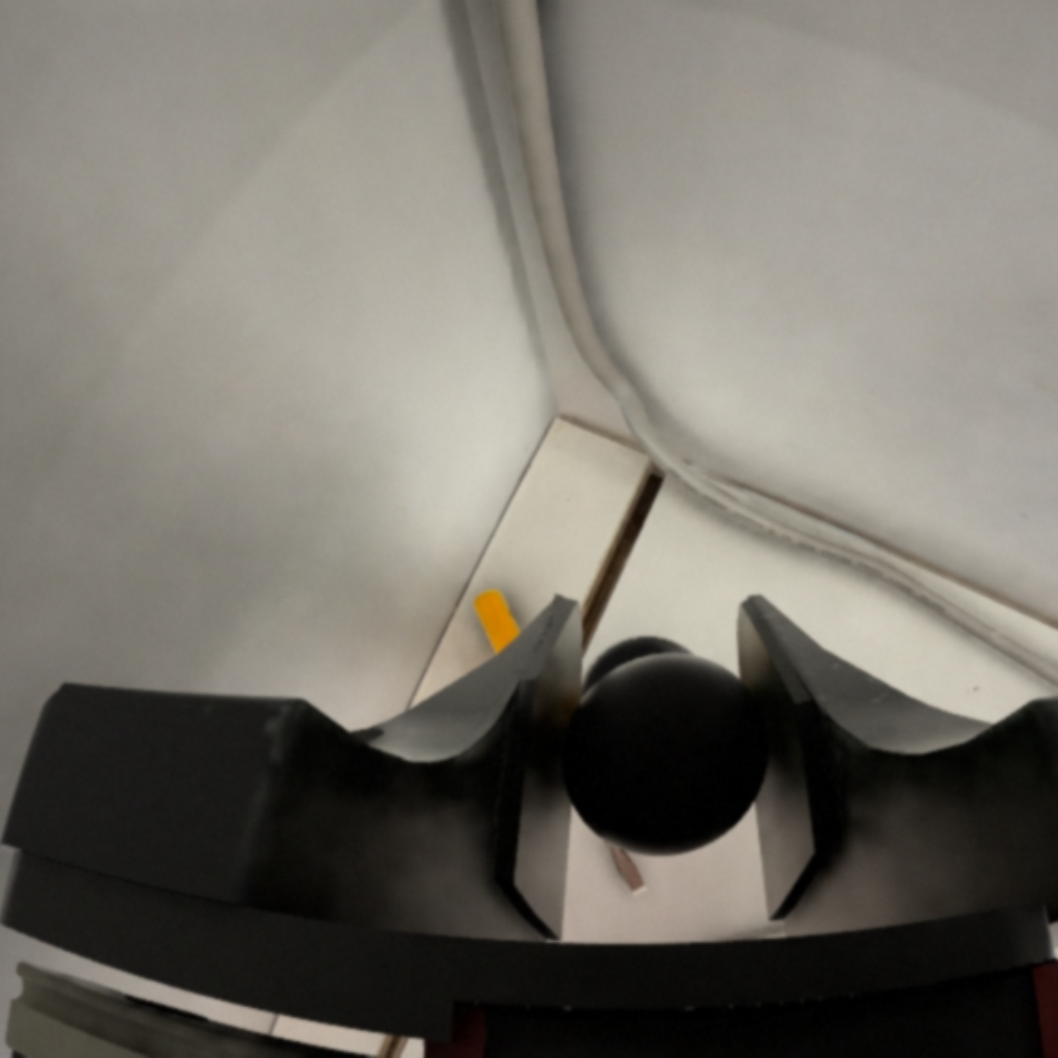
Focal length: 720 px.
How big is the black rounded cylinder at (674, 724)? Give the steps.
True size ≈ 3.1 cm
Opposite edges: (634, 853), (696, 654)
Size in the image = √((696 - 634)² + (853 - 654)²) = 208 px
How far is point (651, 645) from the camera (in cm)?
21.0
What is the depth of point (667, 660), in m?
0.11
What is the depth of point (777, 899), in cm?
10.4
